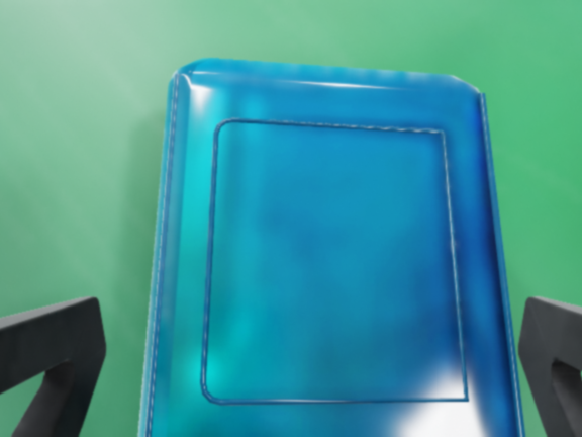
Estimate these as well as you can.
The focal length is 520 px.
Q1. Ignoring left-right and up-down, how far ahead of the fingers along the approach axis is the point at [440, 199], in inches? A rough figure will do. Write numbers in words.
A1. one inch

Q2. Teleop question: on the wrist feed, do I drive up or down to aim at the point at [440, 199]?
A2. up

Q3. The point at [483, 338]: left or right of the hand?
A3. right

Q4. Tell me if the point at [157, 300] is further right than the fingers. Yes or no?
A4. no

